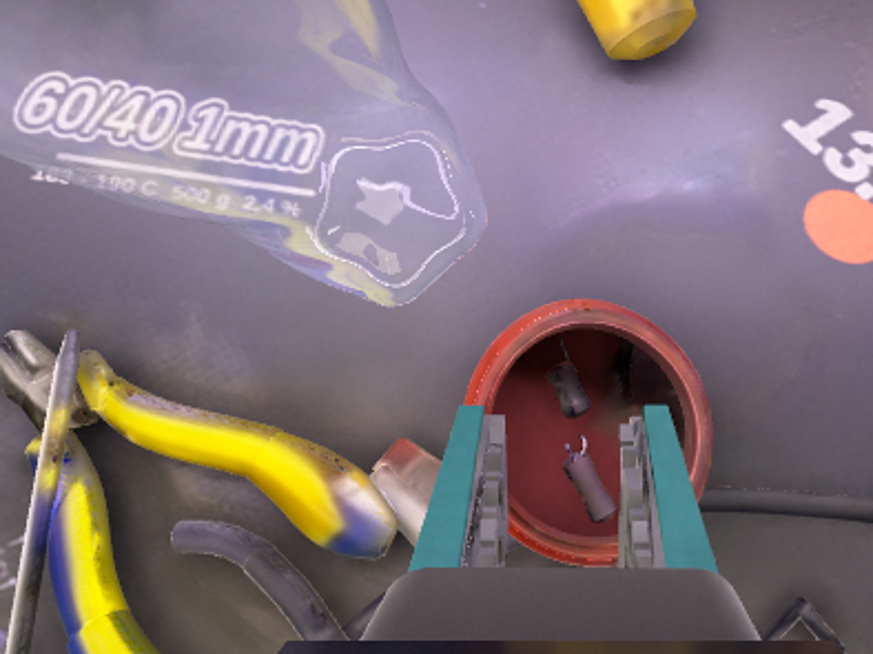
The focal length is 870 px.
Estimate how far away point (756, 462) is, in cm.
23.1
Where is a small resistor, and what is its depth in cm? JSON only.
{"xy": [590, 491], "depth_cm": 20.5}
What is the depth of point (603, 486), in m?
0.208
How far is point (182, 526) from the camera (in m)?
0.224
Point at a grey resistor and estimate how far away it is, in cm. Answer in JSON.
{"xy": [572, 391], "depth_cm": 20.7}
